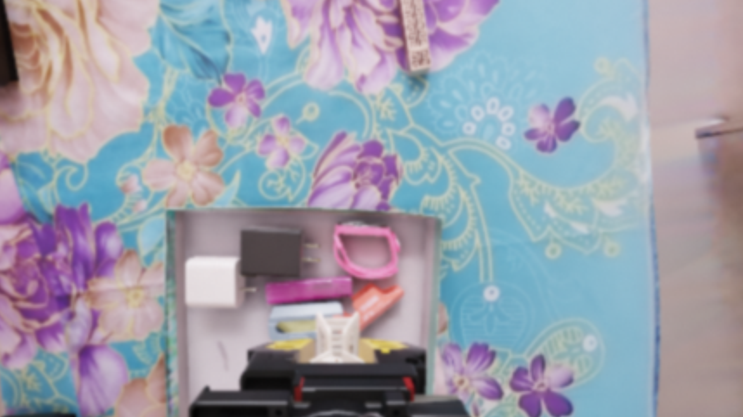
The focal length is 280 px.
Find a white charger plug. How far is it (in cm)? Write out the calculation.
Position in the image: (205, 284)
Opposite edges: (221, 257), (221, 307)
Span in the image = 307 − 257 = 50 px
Physical span ≈ 4.3 cm
Depth = focal length × physical span / span in the image = 280 × 4.3 / 50 = 24.1 cm
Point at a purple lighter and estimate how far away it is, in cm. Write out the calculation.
Position in the image: (326, 289)
Opposite edges: (265, 293), (351, 286)
Span in the image = √((351 − 265)² + (293 − 286)²) = 86 px
Physical span ≈ 8.0 cm
Depth = focal length × physical span / span in the image = 280 × 8.0 / 86 = 26.0 cm
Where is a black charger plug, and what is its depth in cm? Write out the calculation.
Position in the image: (288, 258)
Opposite edges: (280, 228), (280, 276)
Span in the image = 276 − 228 = 48 px
Physical span ≈ 4.1 cm
Depth = focal length × physical span / span in the image = 280 × 4.1 / 48 = 23.9 cm
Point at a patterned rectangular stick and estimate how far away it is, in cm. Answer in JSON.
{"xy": [411, 45], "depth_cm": 23.5}
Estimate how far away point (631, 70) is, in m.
0.24
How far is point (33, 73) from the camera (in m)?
0.25
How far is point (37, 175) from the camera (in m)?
0.26
